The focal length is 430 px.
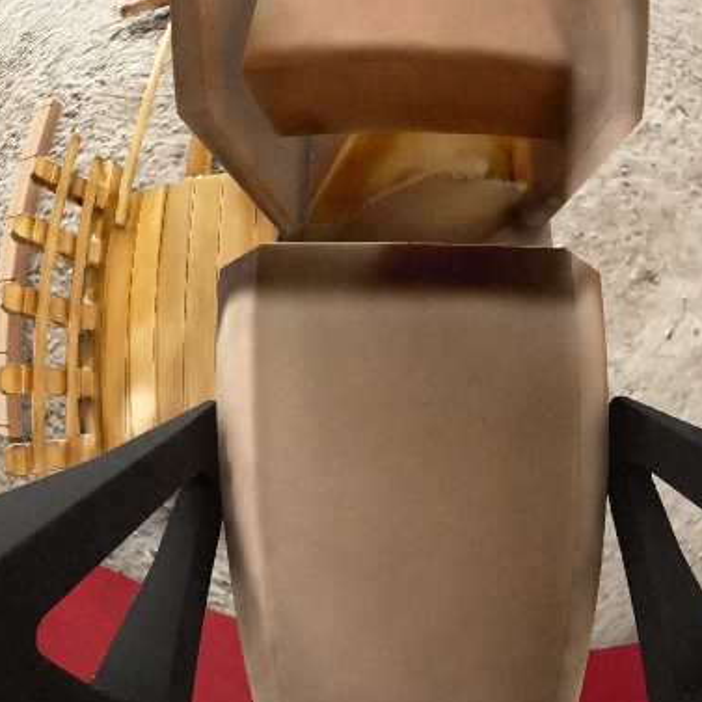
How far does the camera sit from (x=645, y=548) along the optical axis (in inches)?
2.39

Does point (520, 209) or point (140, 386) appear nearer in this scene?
point (520, 209)

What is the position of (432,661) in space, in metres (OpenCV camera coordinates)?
(0.012, 0.055, 0.061)

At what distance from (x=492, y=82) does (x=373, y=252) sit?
0.158 feet

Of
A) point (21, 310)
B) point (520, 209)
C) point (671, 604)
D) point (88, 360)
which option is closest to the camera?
point (671, 604)

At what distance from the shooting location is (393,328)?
0.064 meters

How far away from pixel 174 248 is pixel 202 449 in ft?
1.039

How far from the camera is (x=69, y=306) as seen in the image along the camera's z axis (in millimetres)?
310

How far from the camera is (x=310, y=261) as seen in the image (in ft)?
0.212

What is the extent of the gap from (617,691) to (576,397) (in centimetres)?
50.2

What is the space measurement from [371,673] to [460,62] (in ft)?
0.374

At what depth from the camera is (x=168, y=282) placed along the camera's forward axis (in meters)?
0.341

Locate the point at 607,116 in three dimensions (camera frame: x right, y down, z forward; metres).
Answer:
(0.052, -0.047, 0.067)

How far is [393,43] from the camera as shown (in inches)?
2.72

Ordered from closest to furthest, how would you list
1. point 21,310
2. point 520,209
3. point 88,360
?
point 520,209 → point 21,310 → point 88,360

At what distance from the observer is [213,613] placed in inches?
13.84

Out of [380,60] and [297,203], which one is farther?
[297,203]

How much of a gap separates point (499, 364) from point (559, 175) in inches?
2.72

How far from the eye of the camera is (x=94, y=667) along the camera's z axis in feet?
1.176

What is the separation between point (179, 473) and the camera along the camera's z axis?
0.066 meters

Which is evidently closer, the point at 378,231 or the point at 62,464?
the point at 378,231

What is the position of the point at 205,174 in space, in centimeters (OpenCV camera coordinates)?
(-14.0, -16.2, 36.6)
